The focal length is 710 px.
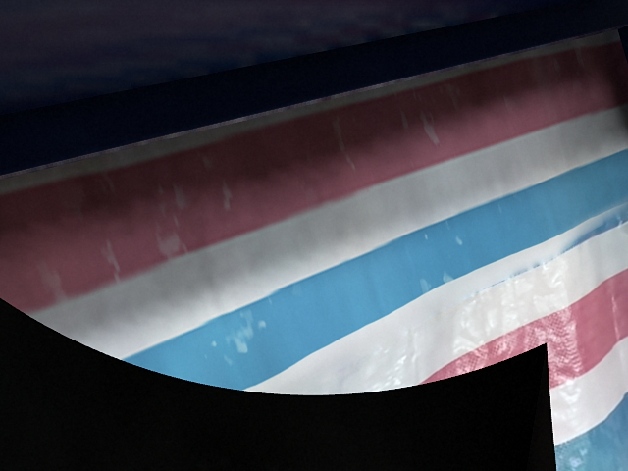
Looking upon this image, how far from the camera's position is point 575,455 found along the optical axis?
0.751 metres

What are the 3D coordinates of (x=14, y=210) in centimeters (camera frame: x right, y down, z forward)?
(-20.7, -1.7, 48.9)

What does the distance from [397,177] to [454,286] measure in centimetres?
12.7

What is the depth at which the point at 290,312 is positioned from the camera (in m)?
0.606

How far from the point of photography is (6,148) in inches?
18.49

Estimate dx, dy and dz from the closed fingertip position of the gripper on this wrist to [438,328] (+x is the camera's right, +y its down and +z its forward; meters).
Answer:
(0.111, 0.068, 0.593)

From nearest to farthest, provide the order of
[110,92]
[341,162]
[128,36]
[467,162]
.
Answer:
[128,36] → [110,92] → [341,162] → [467,162]

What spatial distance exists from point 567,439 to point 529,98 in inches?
14.52

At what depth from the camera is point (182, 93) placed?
53.8cm

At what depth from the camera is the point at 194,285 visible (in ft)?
1.857

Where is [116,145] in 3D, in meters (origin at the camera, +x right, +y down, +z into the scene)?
(-0.142, -0.064, 0.508)

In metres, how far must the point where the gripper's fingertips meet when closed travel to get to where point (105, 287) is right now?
0.439

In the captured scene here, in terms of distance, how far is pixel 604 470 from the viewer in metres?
0.766

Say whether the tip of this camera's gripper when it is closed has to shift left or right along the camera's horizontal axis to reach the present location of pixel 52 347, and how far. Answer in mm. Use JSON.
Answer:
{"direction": "left", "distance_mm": 19}

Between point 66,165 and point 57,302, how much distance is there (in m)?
0.099

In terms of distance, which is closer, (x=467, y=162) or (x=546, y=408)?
(x=546, y=408)

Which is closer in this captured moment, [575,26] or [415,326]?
[415,326]

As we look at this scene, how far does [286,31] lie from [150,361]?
0.262m

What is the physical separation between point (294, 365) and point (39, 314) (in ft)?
0.695

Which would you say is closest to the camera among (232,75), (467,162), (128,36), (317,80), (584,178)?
(128,36)

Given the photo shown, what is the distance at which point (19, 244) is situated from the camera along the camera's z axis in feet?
1.601

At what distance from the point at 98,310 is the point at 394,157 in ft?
1.063

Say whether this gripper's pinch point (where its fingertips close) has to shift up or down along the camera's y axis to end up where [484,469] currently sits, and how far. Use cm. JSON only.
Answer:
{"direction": "up", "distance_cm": 1.8}

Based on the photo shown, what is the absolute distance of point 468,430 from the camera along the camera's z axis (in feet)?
0.059

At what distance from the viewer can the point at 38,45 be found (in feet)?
1.171

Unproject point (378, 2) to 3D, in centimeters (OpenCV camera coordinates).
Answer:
(4.5, -16.4, 49.8)

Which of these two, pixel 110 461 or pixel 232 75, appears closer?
pixel 110 461
